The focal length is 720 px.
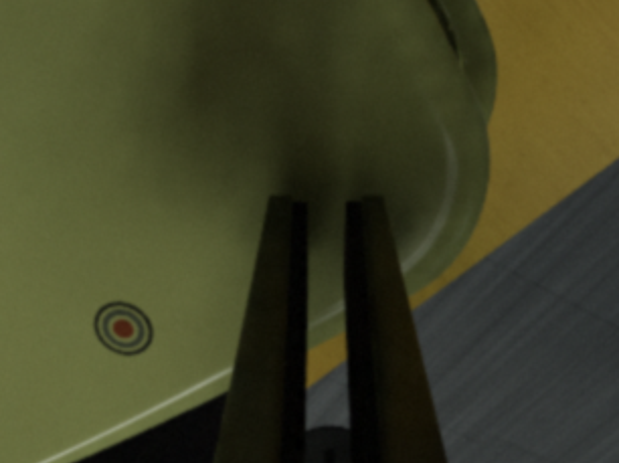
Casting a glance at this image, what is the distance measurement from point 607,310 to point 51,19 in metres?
1.70

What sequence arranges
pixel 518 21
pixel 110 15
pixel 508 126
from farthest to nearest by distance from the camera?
pixel 508 126
pixel 518 21
pixel 110 15

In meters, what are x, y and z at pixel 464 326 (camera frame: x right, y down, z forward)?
(0.361, 0.218, 1.690)

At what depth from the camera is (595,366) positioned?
177.6 cm

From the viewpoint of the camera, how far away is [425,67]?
13.8cm

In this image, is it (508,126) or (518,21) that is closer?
(518,21)

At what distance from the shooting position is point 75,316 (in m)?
0.17

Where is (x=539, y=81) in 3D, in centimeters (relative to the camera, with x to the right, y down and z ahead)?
(16.3, -10.7, 50.1)

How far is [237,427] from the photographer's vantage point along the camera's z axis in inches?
3.99

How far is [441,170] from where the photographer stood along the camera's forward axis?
0.478 ft

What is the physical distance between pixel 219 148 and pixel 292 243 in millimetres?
32

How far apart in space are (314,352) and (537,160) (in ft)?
0.87

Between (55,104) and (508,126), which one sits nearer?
(55,104)

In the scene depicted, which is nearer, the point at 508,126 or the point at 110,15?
the point at 110,15

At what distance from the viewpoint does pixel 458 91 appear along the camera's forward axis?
140 mm

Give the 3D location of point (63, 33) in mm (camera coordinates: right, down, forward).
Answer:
(-50, -41, 146)

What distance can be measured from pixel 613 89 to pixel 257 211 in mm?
429

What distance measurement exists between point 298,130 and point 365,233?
0.092 ft

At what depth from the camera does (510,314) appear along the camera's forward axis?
166.8 cm

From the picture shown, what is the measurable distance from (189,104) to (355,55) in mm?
36

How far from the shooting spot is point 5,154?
15.9 cm

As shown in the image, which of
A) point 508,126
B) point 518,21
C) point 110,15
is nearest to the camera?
point 110,15

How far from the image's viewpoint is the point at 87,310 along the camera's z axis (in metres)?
0.17
